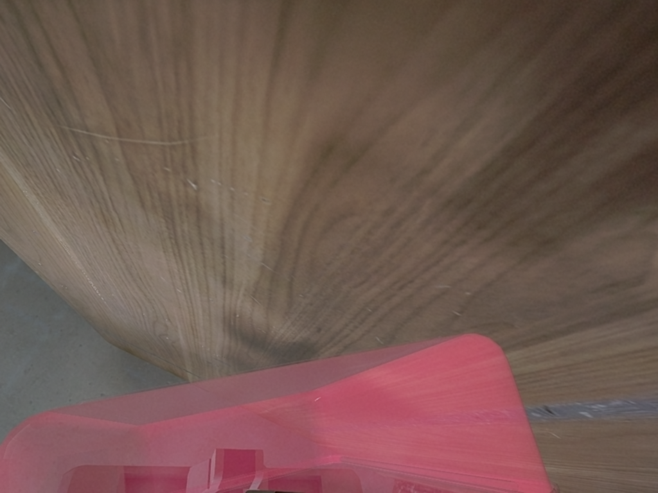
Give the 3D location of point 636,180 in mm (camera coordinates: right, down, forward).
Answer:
(72, -15, 108)

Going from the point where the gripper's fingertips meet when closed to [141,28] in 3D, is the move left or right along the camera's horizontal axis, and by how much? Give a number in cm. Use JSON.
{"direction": "left", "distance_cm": 5.4}

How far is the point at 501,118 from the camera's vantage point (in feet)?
0.357

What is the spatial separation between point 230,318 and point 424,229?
263 mm

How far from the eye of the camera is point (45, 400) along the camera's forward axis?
3.393ft

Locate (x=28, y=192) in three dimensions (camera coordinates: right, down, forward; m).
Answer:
(-0.205, -0.037, 0.317)

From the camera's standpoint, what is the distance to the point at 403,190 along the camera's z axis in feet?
0.482

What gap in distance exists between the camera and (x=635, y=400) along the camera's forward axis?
208 mm

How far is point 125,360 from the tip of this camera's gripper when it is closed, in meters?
1.145

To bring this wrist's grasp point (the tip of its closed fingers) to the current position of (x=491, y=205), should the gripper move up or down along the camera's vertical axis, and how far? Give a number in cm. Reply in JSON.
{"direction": "up", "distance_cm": 6.4}

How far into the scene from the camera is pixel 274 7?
10.8cm

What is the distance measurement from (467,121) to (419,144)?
1.6cm

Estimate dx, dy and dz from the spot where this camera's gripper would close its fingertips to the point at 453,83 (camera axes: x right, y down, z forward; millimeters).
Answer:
(28, -89, 21)

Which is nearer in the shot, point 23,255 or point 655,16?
point 655,16

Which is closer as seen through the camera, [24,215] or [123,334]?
[24,215]

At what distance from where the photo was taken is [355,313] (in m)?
0.258

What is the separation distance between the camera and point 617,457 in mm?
287

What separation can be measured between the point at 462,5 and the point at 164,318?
1.611ft

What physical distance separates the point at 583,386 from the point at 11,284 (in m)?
1.240

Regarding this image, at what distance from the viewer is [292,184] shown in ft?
0.561

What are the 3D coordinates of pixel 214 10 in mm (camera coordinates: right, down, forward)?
(-29, -59, 116)

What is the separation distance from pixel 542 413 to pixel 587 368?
0.086 m

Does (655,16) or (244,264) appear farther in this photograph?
(244,264)

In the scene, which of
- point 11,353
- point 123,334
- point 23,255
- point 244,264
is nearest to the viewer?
point 244,264

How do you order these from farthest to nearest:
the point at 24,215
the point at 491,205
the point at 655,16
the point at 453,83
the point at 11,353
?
the point at 11,353 > the point at 24,215 > the point at 491,205 > the point at 453,83 > the point at 655,16

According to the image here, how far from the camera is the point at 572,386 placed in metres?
0.223

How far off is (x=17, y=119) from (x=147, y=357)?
0.888 meters
